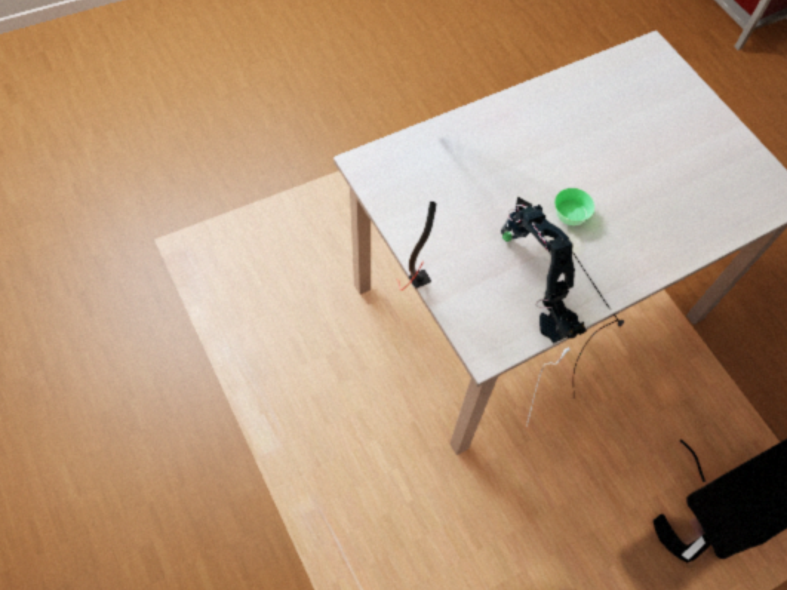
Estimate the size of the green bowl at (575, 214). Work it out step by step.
Physical size ~ 10.6 cm
Edge pixels: (556, 206), (594, 206)
Size in the image = 594 - 556 = 38 px
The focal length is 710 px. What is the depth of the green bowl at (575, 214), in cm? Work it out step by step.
Depth = focal length * physical size / size in the image = 710 * 10.6 / 38 = 198.1 cm
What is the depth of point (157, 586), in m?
2.186
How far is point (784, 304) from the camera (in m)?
2.807
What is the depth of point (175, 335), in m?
2.548
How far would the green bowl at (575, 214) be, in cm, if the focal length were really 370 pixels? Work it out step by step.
Depth = focal length * physical size / size in the image = 370 * 10.6 / 38 = 103.2 cm
